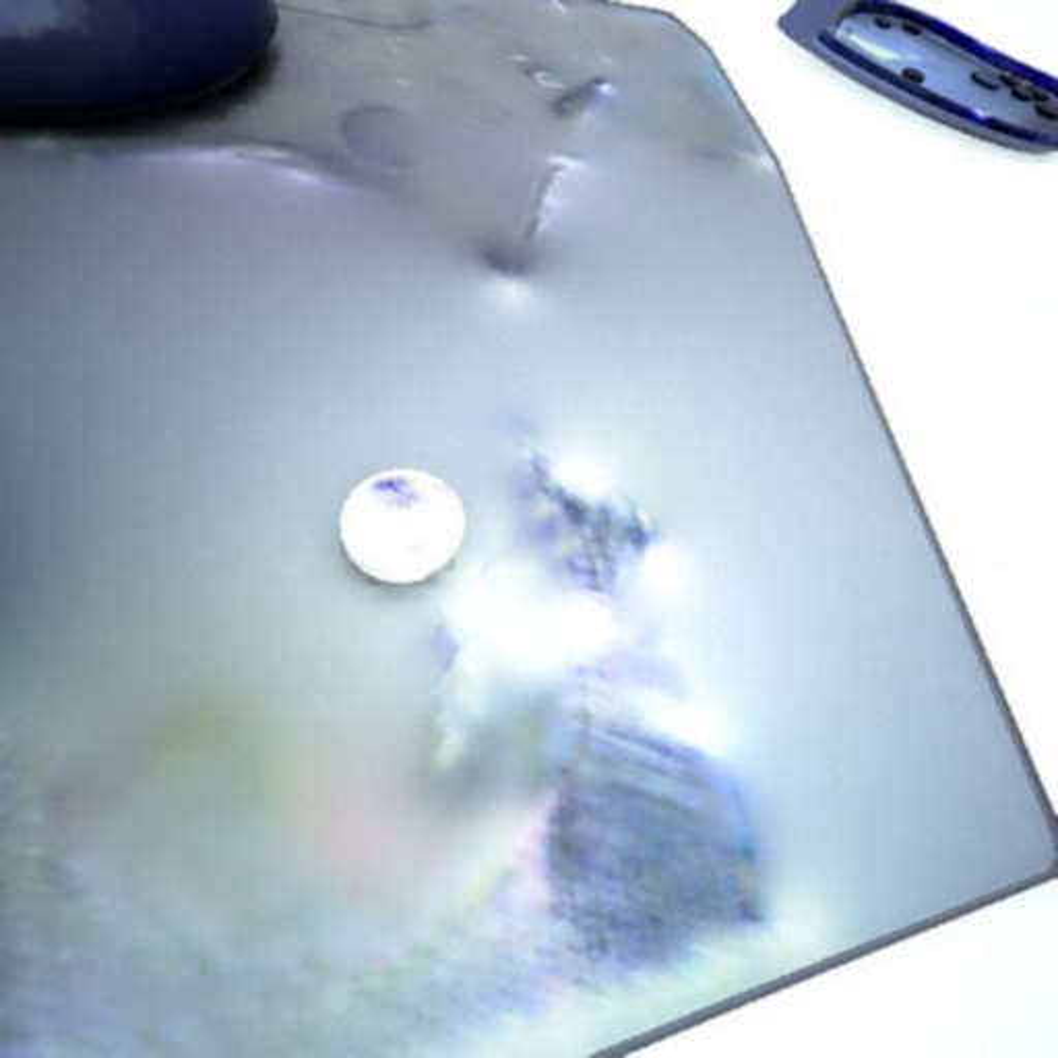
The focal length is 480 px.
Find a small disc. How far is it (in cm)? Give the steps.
Position in the image: (393, 538)
Endpoints: (341, 525), (464, 525)
Apparent size = 464 - 341 = 123 px
Real size ~ 2.0 cm
Distance from the camera = focal length * real size / apparent size = 480 * 2.0 / 123 = 7.8 cm
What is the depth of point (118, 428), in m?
0.084
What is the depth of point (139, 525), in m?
0.077
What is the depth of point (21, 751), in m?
0.062
